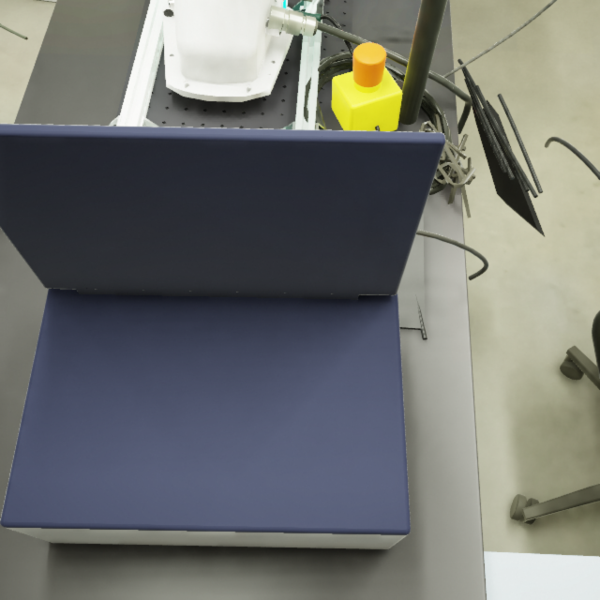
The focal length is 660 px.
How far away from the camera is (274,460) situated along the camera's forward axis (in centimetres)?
55.3

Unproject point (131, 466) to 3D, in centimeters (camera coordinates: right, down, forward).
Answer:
(-14.1, 14.0, 55.0)

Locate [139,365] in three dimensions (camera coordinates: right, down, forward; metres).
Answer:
(-0.144, 0.059, 0.589)

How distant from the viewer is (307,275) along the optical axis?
578 millimetres

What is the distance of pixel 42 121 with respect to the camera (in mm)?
880

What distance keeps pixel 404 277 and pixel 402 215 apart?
0.285 meters

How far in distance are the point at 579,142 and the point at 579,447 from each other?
0.959 m

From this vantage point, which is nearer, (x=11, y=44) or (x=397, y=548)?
(x=397, y=548)

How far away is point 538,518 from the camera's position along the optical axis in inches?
59.99

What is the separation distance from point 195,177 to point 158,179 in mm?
26

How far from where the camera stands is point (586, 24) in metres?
2.246

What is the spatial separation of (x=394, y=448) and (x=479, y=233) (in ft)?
4.639

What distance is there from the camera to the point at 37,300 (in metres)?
0.758

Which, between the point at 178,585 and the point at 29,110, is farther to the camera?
the point at 29,110

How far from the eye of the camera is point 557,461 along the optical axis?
1583mm

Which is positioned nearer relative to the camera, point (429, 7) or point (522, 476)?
point (429, 7)

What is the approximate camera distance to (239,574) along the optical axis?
0.627 m
